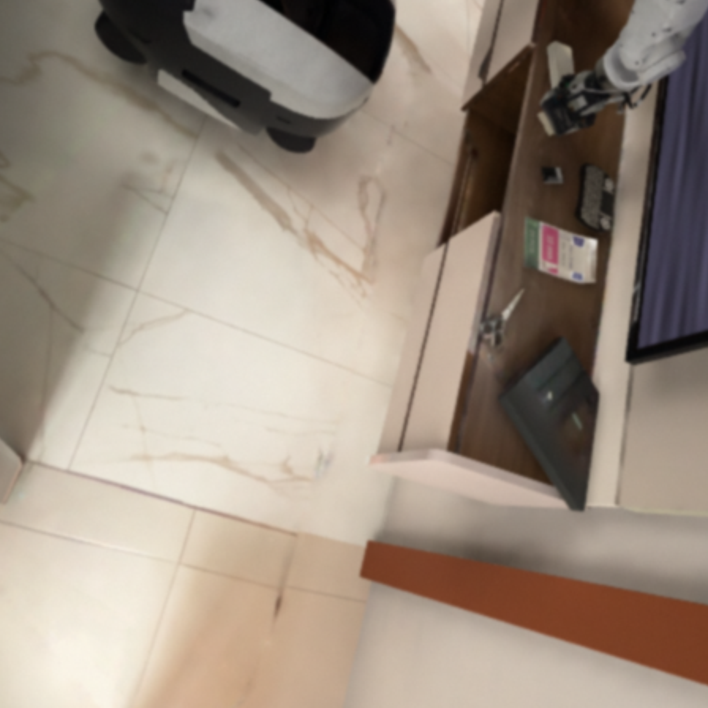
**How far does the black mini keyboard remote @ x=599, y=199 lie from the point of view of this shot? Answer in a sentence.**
Judging by eye, the black mini keyboard remote @ x=599, y=199 is 4 feet from the camera.

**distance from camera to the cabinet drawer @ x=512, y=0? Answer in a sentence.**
Measured from the camera, the cabinet drawer @ x=512, y=0 is 5 feet away.

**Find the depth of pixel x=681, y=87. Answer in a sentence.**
From the viewpoint of this photo, pixel x=681, y=87 is 4 feet away.

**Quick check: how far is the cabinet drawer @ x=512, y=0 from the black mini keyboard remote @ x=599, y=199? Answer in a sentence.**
The straight-line distance between the cabinet drawer @ x=512, y=0 and the black mini keyboard remote @ x=599, y=199 is 2 feet.

